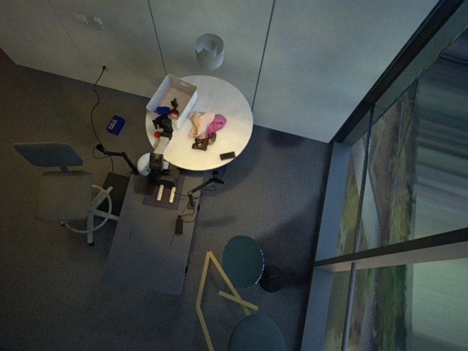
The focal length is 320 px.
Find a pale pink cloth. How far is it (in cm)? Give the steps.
Pixel: (203, 121)
Opposite edges: (200, 111), (202, 137)
Apparent size = sqrt((202 - 200)^2 + (137 - 111)^2) = 26 px
Real size: about 22.2 cm
Depth = focal length * real size / apparent size = 320 * 22.2 / 26 = 273.2 cm
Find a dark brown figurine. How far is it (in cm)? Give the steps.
Pixel: (209, 141)
Opposite edges: (191, 147), (215, 139)
Apparent size = sqrt((215 - 191)^2 + (147 - 139)^2) = 25 px
Real size: about 20.9 cm
Depth = focal length * real size / apparent size = 320 * 20.9 / 25 = 267.5 cm
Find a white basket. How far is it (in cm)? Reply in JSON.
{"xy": [180, 92], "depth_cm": 280.8}
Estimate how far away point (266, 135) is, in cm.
394.8
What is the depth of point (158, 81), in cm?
361.1
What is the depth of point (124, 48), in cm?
320.4
